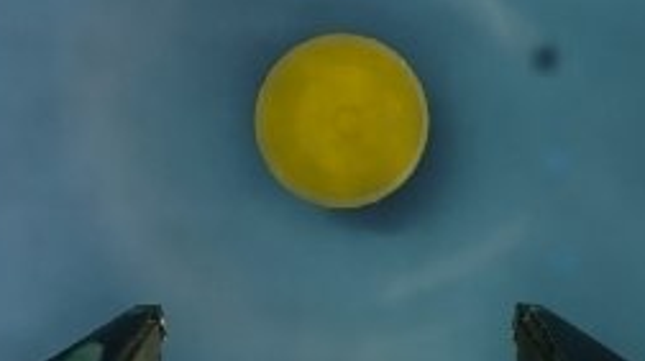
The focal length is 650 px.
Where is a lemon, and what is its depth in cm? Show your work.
Location: (326, 90)
Endpoints: (341, 33), (341, 207)
Apparent size = 207 − 33 = 174 px
Actual size ≈ 3.1 cm
Distance = focal length × actual size / apparent size = 650 × 3.1 / 174 = 11.6 cm
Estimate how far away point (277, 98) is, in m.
0.110
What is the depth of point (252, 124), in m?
0.131
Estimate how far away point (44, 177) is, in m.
0.113
